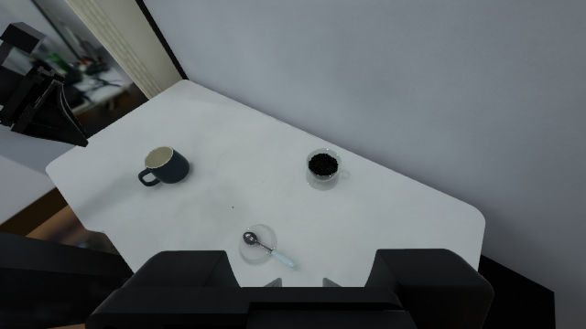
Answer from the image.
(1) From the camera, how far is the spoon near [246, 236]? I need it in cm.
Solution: 45.1
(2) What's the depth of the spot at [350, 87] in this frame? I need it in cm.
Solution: 44.7
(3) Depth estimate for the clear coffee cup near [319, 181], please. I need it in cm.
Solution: 46.8
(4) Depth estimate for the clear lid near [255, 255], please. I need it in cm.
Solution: 42.7
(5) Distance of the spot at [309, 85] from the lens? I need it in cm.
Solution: 51.8
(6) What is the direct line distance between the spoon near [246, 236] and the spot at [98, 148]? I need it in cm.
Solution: 69.5
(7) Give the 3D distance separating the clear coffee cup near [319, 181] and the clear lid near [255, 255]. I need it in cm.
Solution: 22.9
